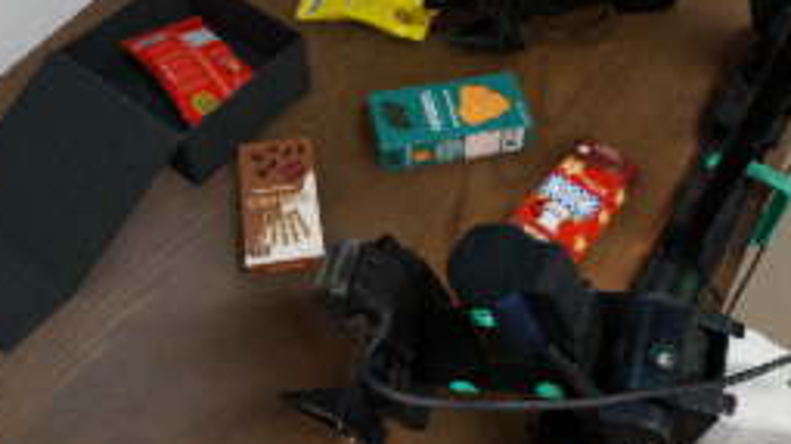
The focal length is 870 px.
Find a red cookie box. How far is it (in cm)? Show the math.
Position in the image: (584, 200)
Edge pixels: (546, 174), (607, 223)
Span in pixels = √((607 - 546)² + (223 - 174)²) = 78 px
Physical span ≈ 7.5 cm
Depth = focal length × physical span / span in pixels = 870 × 7.5 / 78 = 83.7 cm
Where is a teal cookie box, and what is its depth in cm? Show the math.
Position in the image: (414, 135)
Edge pixels: (372, 133), (527, 108)
Span in pixels = √((527 - 372)² + (133 - 108)²) = 157 px
Physical span ≈ 16.6 cm
Depth = focal length × physical span / span in pixels = 870 × 16.6 / 157 = 92.0 cm
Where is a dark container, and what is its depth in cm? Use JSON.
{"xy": [75, 175], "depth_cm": 86.6}
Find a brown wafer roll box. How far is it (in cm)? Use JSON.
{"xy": [274, 240], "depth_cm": 83.9}
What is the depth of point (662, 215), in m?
0.885
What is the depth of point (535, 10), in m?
0.948
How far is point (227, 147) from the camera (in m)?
0.923
